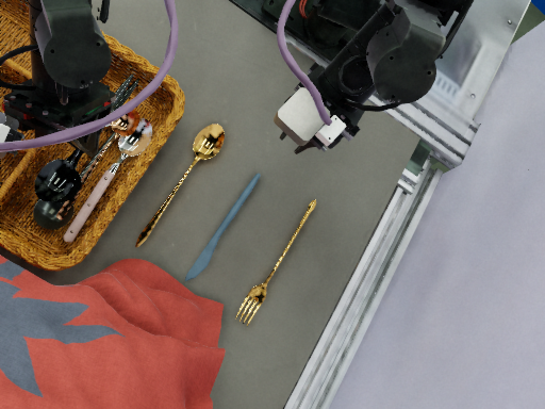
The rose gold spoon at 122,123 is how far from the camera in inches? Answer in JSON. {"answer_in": 31.1}
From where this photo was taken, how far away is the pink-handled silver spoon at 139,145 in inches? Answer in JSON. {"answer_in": 31.3}
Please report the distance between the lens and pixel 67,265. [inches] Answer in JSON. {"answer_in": 26.8}
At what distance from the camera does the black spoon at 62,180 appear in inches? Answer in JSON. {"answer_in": 26.7}
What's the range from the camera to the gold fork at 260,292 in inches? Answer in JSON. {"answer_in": 31.5}
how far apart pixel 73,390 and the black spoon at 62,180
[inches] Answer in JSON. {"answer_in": 10.5}
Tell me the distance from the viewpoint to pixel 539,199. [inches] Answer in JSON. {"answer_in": 26.7}
